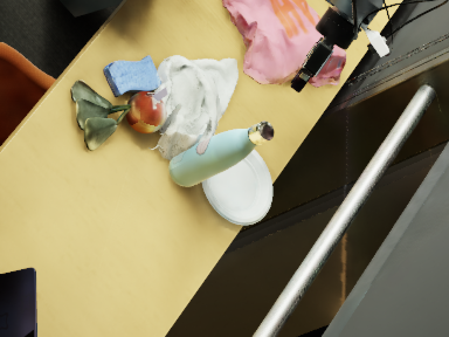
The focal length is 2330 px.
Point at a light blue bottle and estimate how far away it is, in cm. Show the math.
Pixel: (208, 156)
Edges: (204, 140), (220, 173)
Span in pixels = sqrt((220 - 204)^2 + (173 - 140)^2) = 37 px
Real span ≈ 6.7 cm
Distance from the camera = focal length * real span / span in pixels = 2330 * 6.7 / 37 = 421.9 cm
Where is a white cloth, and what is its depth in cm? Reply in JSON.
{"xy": [201, 96], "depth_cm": 441.9}
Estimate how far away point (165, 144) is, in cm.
437.4
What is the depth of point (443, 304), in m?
3.573
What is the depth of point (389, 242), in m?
3.944
